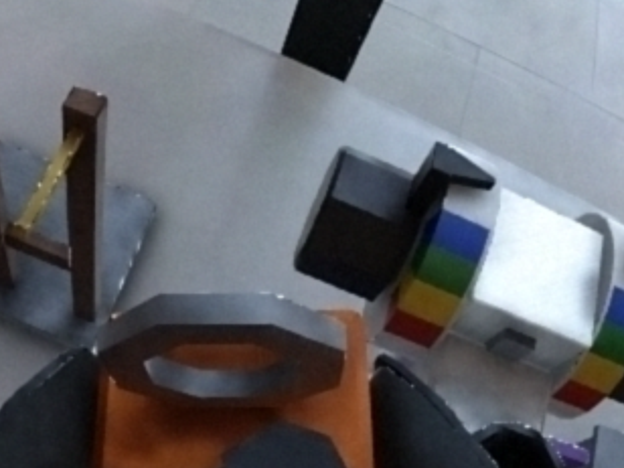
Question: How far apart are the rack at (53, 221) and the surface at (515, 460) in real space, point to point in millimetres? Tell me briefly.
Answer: Looks like 289 mm.

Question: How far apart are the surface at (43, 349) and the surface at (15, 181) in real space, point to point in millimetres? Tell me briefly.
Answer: Looks like 96 mm.

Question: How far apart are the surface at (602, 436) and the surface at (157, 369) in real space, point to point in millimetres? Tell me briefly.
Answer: Looks like 261 mm.

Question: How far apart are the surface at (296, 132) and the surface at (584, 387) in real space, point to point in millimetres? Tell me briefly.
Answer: Looks like 301 mm.

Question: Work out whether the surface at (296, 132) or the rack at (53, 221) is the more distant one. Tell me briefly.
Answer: It's the surface at (296, 132).

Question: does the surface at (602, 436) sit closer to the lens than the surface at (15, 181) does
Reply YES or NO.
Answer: YES.

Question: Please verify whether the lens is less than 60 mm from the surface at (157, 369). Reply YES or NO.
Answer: NO.

